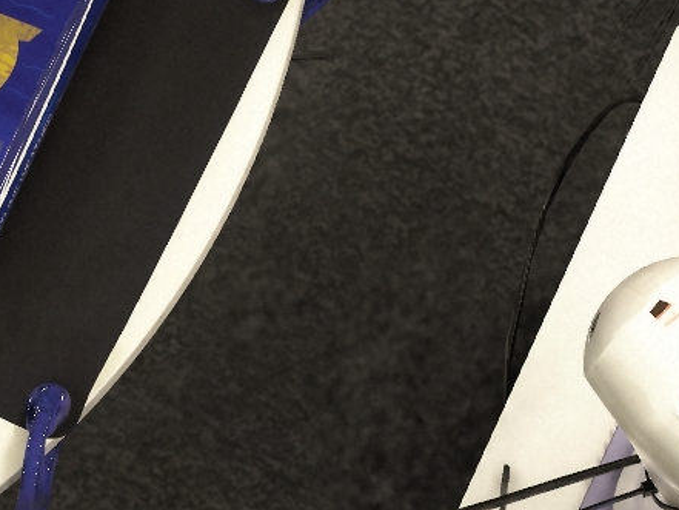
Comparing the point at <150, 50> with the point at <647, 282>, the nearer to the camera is the point at <647, 282>.
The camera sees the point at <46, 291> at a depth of 6.6 feet.
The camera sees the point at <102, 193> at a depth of 6.6 feet.
